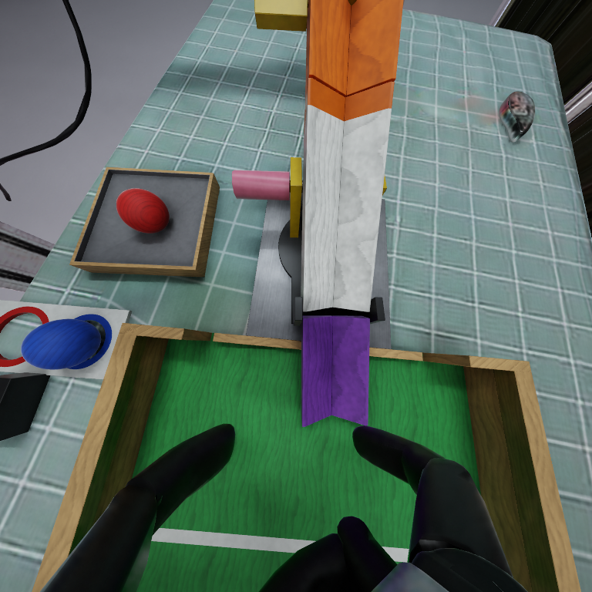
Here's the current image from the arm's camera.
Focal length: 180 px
the depth at the red ball at <155, 216>? I need it in inches. A rough figure will do.
=> 7
Compute the depth of the pin at <241, 185> in camera coordinates. I need it in inches. A rough figure will do.
=> 6
Could you check if the blue ball at <83, 343> is closer to the camera than 10 inches?
=> Yes
Identify the one closer to the camera: pixel <449, 526> or pixel <183, 48>.
=> pixel <449, 526>
